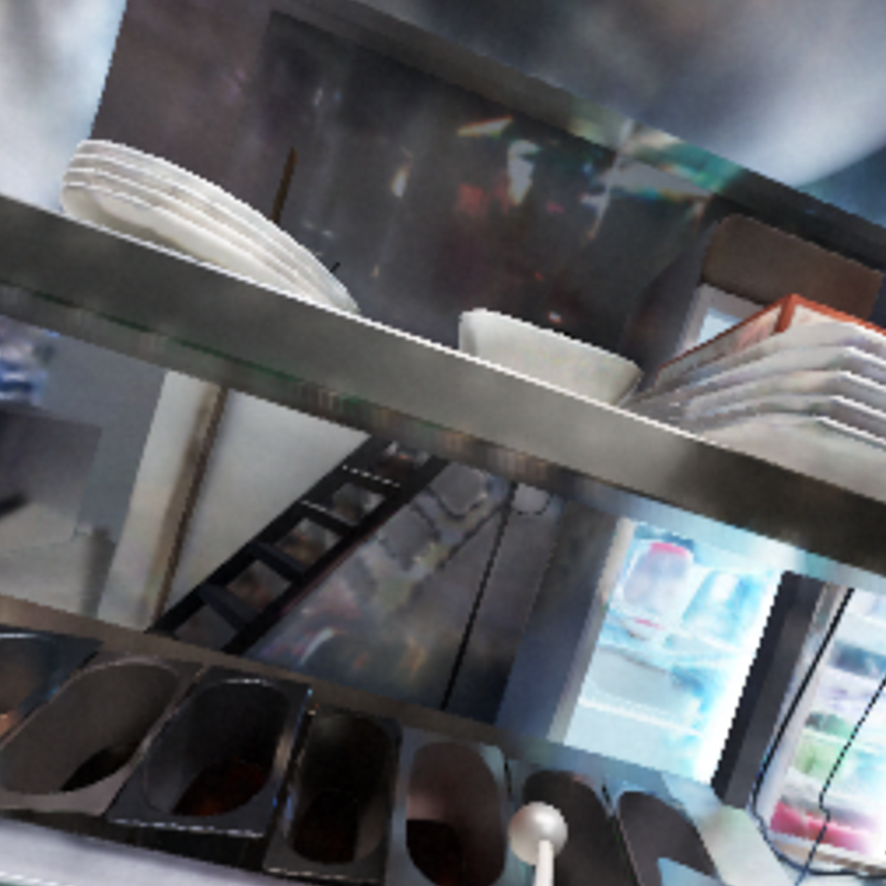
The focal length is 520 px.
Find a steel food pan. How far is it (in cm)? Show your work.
Pixel: (355, 747)
Endpoints: (287, 787), (391, 810)
Apparent span = sqrt((391 - 287)^2 + (810 - 787)^2) = 107 px
Real span: about 9.5 cm
Depth = focal length * real span / apparent span = 520 * 9.5 / 107 = 46.2 cm
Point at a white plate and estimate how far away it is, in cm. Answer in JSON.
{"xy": [800, 358], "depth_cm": 26.0}
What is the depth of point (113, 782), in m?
0.353
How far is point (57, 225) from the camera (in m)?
0.221
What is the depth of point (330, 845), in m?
0.445
